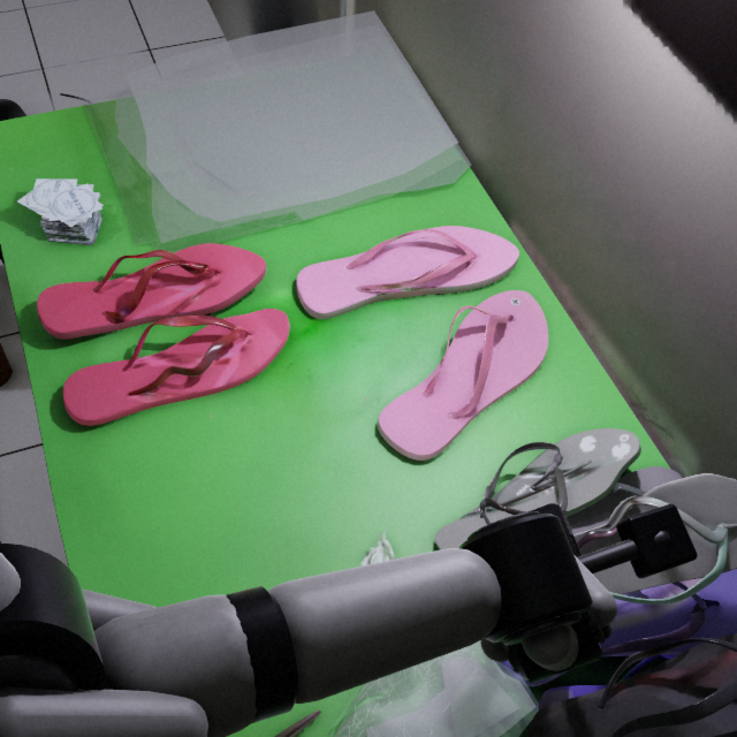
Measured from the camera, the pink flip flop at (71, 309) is 0.982 m away.
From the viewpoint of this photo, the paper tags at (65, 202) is 1.065 m away.
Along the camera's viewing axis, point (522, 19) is 0.972 m out.
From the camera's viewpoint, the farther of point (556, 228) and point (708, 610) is point (556, 228).
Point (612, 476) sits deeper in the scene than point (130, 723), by 0.472 m.
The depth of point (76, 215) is 1.053 m.
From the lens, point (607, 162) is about 0.893 m away.
